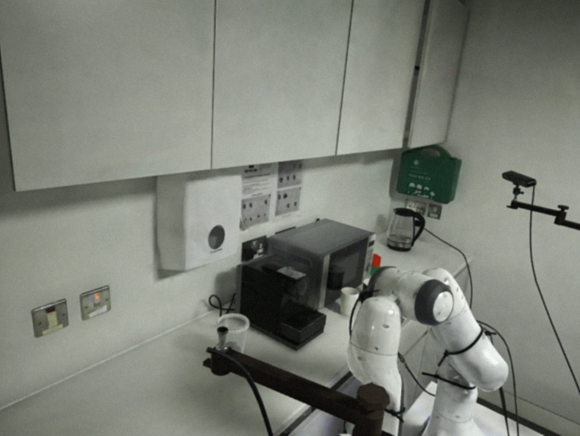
Is the coffee maker at (x=263, y=281) more remote from the camera than the cupboard door at (x=443, y=37)? True or false?
false

From the surface at (x=282, y=341), how far is the coffee maker at (x=263, y=281)?
approximately 0.7 ft

what is distance of the glass kettle at (x=404, y=220) to the camera
approximately 8.0 ft

From this vantage point, how far off is the surface at (x=494, y=337)?
approximately 8.2 ft

Give the depth of the surface at (x=282, y=341) relative to the camera.
approximately 4.9 ft

The surface at (x=285, y=155) — depth?
approximately 4.4 ft

